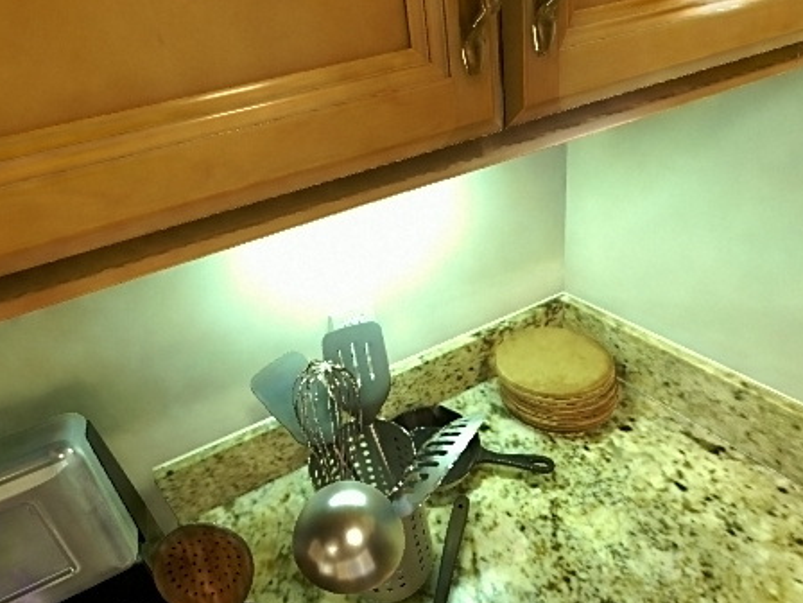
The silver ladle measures 0.091 m across.
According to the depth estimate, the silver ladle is 0.331 m from the camera.
